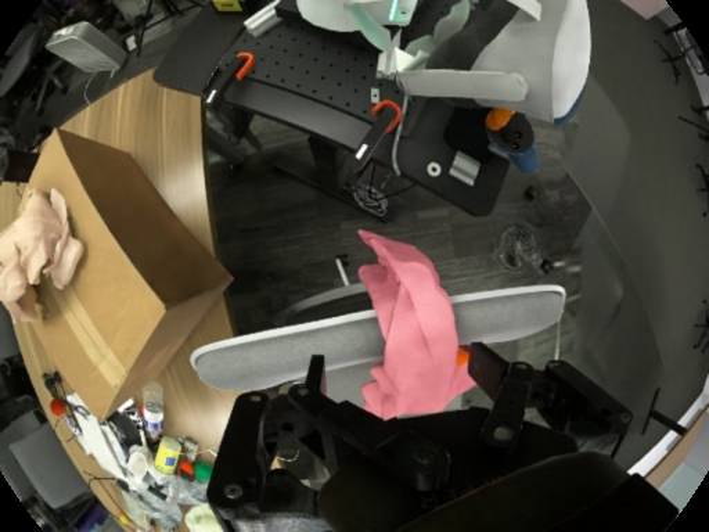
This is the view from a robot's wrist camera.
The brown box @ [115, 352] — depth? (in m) 0.315 m
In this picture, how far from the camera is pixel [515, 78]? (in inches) 6.0 in
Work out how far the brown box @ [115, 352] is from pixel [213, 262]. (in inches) 11.0 in
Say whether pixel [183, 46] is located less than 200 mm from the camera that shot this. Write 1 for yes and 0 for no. 0
